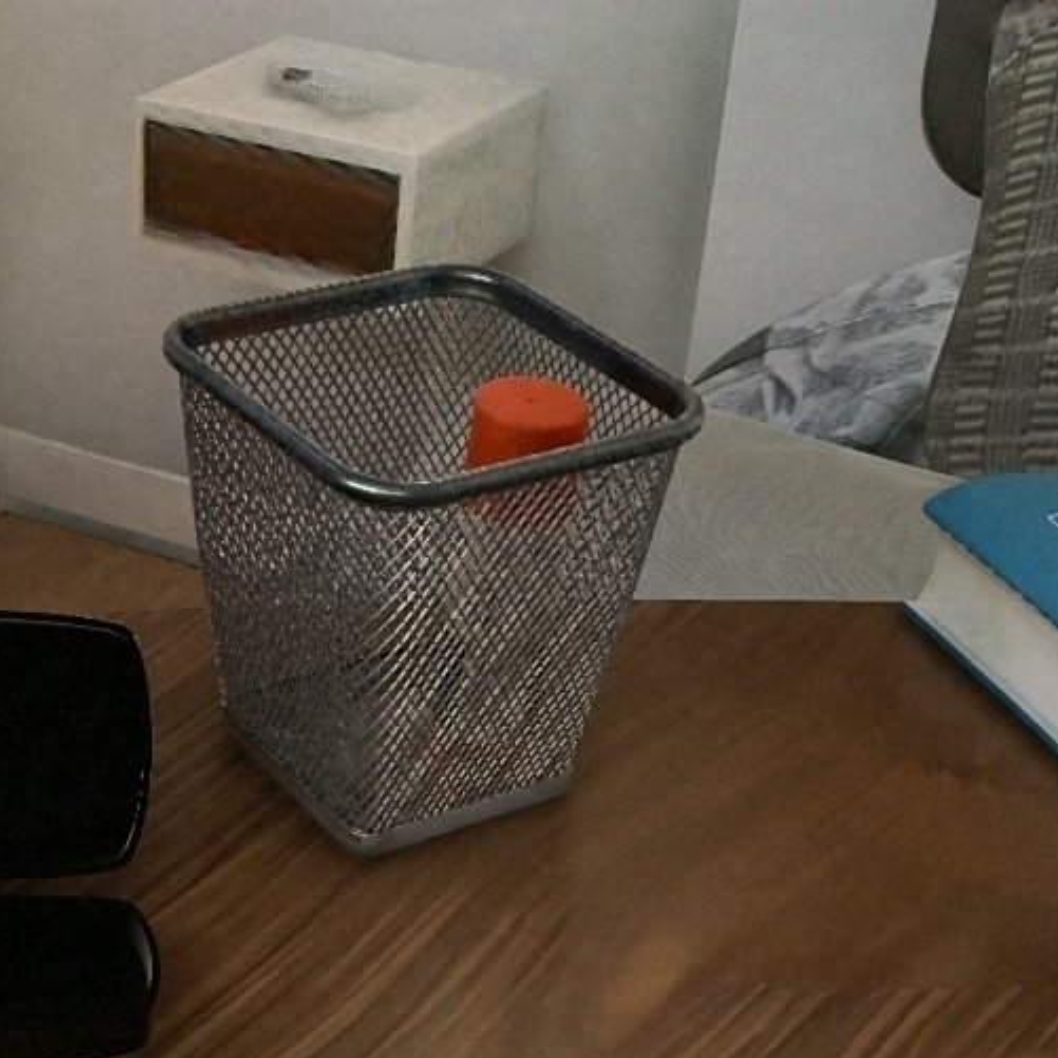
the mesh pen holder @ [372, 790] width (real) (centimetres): 11.0
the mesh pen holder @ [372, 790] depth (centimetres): 56.5
